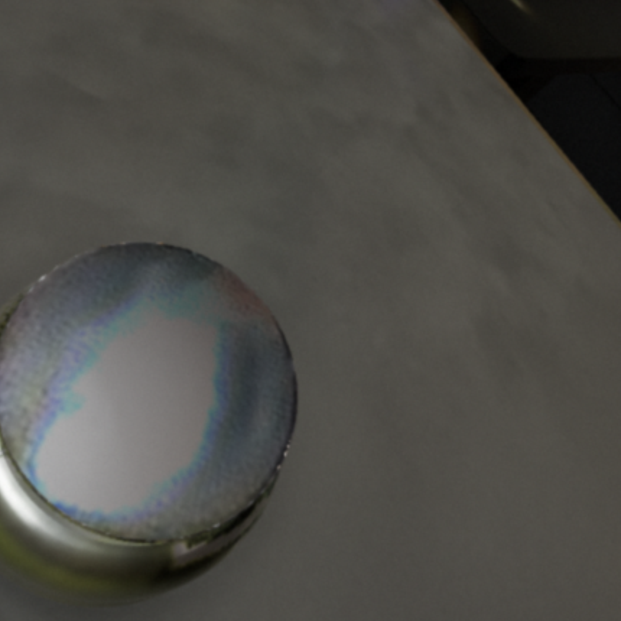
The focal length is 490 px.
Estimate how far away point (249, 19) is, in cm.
28.1
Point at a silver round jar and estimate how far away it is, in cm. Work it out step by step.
Pixel: (188, 386)
Edges: (144, 241), (144, 545)
Apparent span = 545 - 241 = 304 px
Real span: about 6.0 cm
Depth = focal length * real span / apparent span = 490 * 6.0 / 304 = 9.7 cm
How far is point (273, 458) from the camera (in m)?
0.098
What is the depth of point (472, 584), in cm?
17.1
